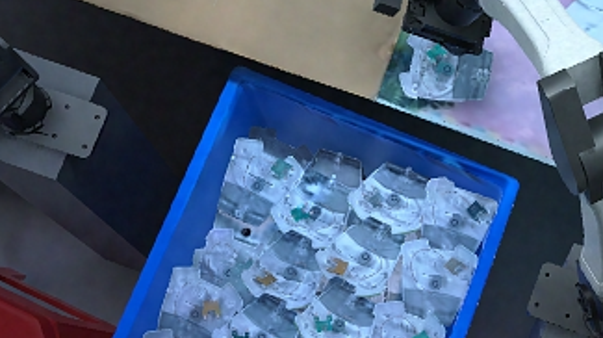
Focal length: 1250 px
Prompt: Width across the plastic shell @ (364, 201), please. Use m. A rough figure will do. Digits only.
Response: 0.1

Prompt: What's the camera depth reading for the plastic shell @ (364, 201)? Use m. A rough figure will do. Digits only.
Response: 1.7

